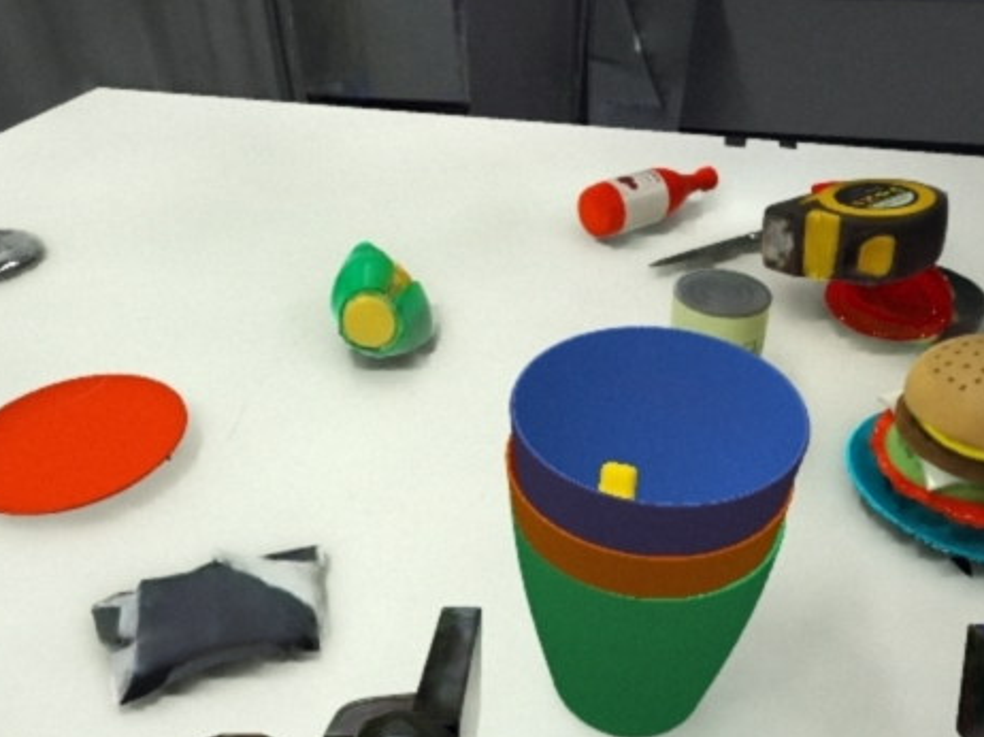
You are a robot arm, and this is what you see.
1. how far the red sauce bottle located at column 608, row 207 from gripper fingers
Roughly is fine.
about 16 inches
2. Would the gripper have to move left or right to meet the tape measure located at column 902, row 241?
right
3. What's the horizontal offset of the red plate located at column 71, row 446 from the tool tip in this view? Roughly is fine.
10 inches to the left
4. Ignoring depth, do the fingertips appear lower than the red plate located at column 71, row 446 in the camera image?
yes
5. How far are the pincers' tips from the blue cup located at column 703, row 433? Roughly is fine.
about 4 inches
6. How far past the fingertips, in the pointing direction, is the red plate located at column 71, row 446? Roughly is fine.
about 8 inches
